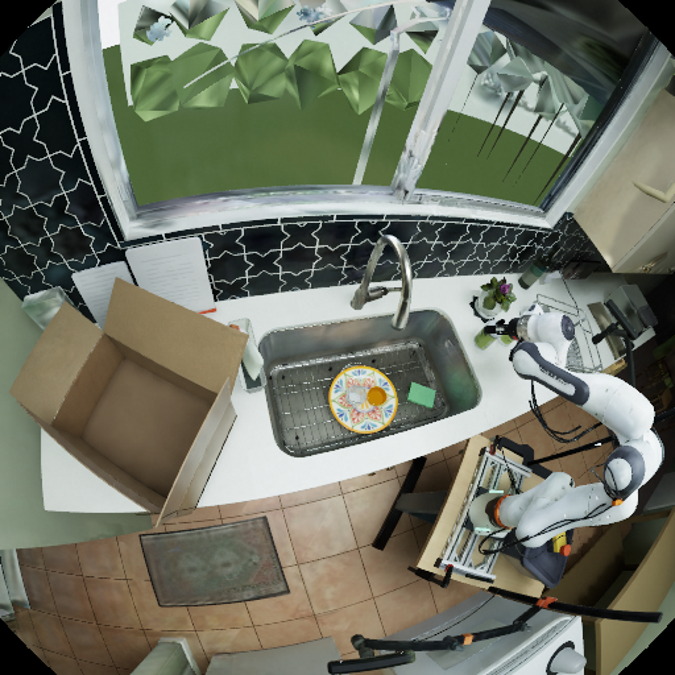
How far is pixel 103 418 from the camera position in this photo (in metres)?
0.697

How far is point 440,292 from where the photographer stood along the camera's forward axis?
1168 mm

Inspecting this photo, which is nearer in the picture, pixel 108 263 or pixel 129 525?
pixel 108 263

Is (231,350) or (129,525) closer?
(231,350)

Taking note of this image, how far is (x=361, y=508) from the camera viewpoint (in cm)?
152.2

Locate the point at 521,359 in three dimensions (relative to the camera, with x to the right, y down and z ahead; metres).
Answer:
(0.476, 0.056, 0.681)

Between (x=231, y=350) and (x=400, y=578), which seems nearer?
(x=231, y=350)

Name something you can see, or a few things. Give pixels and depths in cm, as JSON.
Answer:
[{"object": "brown cardboard box", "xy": [139, 392], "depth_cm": 76.4}, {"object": "faucet", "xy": [401, 315], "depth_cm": 72.2}, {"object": "patterned plate", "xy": [360, 414], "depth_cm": 108.3}, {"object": "floor mat", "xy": [219, 559], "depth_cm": 123.3}]

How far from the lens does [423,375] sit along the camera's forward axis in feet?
4.083

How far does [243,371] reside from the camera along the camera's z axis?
86.6 cm

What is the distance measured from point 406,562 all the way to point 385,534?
289 millimetres

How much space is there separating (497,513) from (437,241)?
0.948 m

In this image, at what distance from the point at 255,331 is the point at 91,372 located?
0.532 metres

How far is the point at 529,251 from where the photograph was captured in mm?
1182

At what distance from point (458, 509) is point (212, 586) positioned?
4.394ft

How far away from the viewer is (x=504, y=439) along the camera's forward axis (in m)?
1.114

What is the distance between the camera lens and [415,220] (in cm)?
87.3

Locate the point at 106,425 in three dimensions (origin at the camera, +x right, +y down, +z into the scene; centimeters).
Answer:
(-69.1, 26.2, 69.1)
